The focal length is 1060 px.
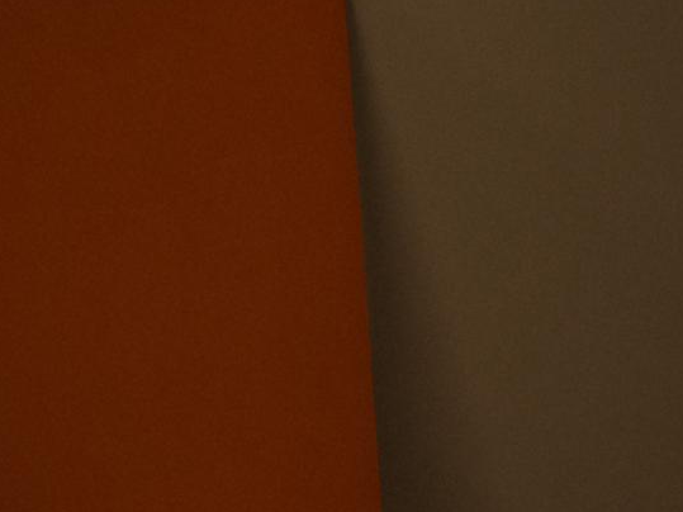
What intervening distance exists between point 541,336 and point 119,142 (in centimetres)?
16.8

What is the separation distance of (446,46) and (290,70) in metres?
0.073

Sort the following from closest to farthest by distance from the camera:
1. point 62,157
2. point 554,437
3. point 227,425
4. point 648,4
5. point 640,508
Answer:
1. point 648,4
2. point 640,508
3. point 554,437
4. point 62,157
5. point 227,425

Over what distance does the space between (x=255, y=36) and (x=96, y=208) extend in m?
0.094

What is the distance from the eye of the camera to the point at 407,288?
0.423 m

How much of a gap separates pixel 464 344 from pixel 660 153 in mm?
121

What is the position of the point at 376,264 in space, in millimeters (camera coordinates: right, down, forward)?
(15, 3, 441)

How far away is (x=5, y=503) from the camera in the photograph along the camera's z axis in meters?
0.378

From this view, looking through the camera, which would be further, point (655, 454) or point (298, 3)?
point (298, 3)

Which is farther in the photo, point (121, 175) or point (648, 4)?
point (121, 175)

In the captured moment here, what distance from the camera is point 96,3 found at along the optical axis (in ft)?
1.255

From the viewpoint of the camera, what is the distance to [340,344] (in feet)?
1.458

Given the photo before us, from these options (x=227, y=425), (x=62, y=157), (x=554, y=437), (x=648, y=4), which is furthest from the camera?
(x=227, y=425)

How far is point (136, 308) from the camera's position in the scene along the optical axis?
1.306 feet

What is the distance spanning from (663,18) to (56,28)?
8.21 inches

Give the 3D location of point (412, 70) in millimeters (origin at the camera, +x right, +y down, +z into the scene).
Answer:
(27, -70, 401)

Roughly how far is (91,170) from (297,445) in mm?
142

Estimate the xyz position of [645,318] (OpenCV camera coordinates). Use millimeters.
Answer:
(88, 18, 311)

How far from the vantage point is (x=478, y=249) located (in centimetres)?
37.8

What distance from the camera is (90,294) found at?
0.389 meters

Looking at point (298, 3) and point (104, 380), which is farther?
point (298, 3)

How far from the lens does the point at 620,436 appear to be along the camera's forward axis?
326 millimetres

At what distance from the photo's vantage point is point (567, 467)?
0.350 metres
